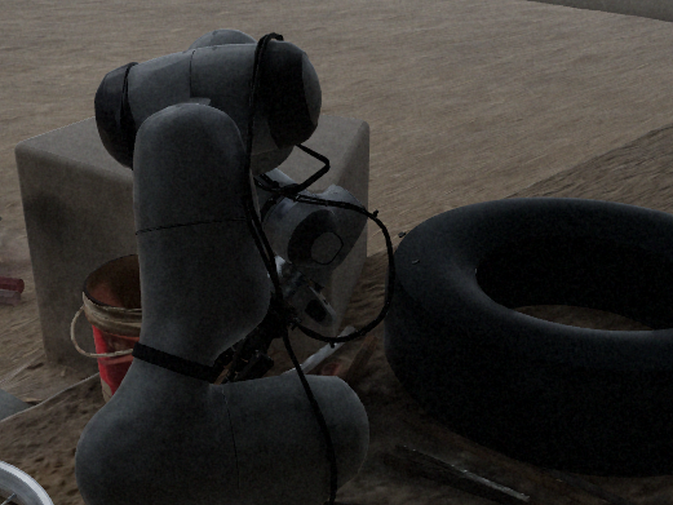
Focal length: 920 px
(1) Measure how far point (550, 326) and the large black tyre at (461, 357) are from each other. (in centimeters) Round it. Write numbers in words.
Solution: Thirteen centimetres
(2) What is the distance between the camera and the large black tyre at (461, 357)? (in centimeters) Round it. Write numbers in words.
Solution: One hundred thirty centimetres
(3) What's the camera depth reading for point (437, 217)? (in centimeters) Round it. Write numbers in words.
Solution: One hundred sixty-eight centimetres
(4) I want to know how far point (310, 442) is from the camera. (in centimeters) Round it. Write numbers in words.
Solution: Seventy-seven centimetres
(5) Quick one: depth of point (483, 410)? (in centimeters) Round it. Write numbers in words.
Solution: One hundred thirty centimetres
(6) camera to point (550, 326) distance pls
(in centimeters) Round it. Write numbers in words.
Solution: One hundred thirty centimetres
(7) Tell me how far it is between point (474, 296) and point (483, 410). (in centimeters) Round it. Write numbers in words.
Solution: Eighteen centimetres
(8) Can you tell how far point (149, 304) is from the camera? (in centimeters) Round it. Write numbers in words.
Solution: Seventy-seven centimetres
